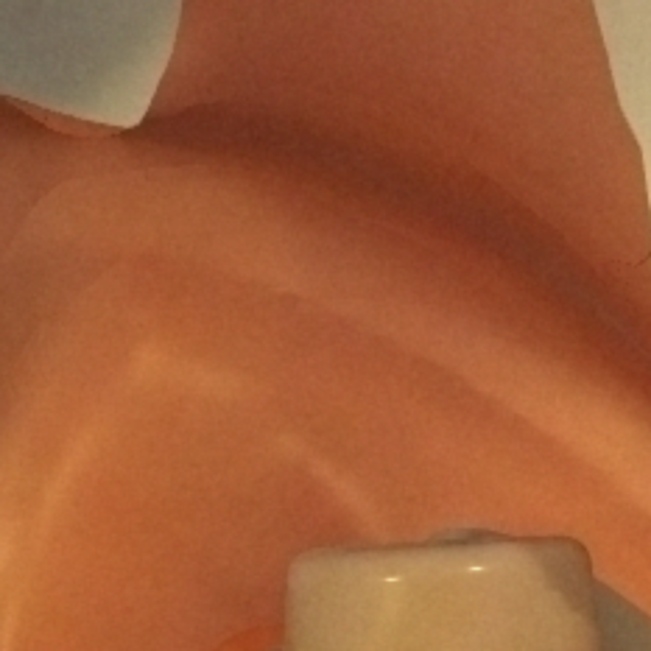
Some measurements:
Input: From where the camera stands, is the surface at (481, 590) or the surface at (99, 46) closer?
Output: the surface at (481, 590)
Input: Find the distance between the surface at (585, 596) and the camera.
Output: 11.9 cm
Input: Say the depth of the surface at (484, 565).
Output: 11.4 cm
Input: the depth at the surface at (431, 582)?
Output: 11.4 cm
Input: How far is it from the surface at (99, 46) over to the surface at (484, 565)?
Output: 14.9 cm
